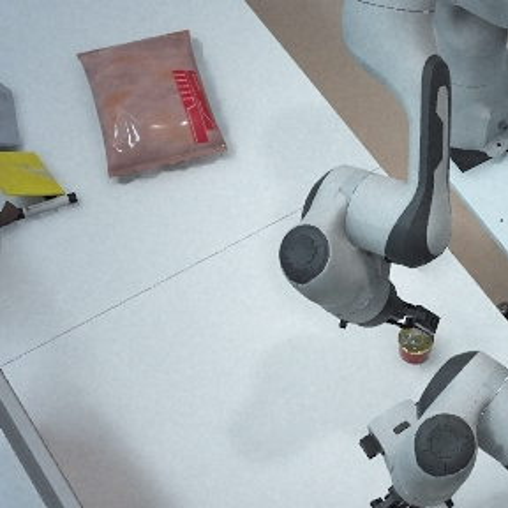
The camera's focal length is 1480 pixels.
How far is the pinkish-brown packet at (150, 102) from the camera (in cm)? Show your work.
Physical span ≈ 17.2 cm
Opposite edges: (98, 116), (204, 88)
Span in pixels = sqrt((204 - 98)^2 + (116 - 88)^2) = 110 px
Distance = focal length * physical span / span in pixels = 1480 * 17.2 / 110 = 231.4 cm
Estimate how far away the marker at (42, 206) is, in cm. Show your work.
Physical span ≈ 9.1 cm
Opposite edges: (17, 214), (75, 197)
Span in pixels = sqrt((75 - 17)^2 + (214 - 197)^2) = 60 px
Distance = focal length * physical span / span in pixels = 1480 * 9.1 / 60 = 224.5 cm
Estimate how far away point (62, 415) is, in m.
2.101
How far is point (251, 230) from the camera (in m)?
2.294
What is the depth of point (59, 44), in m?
2.491
